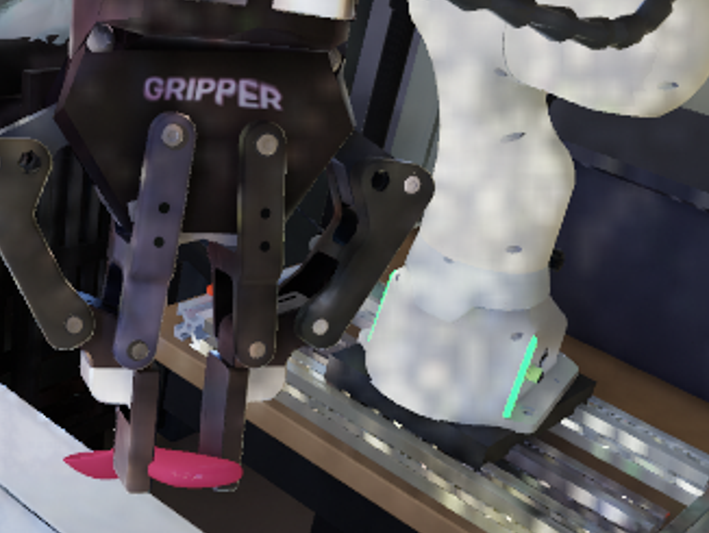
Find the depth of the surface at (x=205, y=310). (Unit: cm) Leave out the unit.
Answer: 109.5
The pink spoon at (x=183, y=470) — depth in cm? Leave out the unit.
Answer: 27.9
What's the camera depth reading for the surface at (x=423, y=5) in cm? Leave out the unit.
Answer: 90.2
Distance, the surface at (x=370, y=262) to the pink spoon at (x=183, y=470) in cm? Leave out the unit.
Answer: 7.9
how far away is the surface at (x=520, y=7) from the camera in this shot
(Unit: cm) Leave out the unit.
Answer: 36.6
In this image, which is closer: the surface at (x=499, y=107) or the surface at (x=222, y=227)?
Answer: surface at (x=222, y=227)
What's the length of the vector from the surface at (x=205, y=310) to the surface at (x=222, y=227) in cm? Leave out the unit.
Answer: 81.2
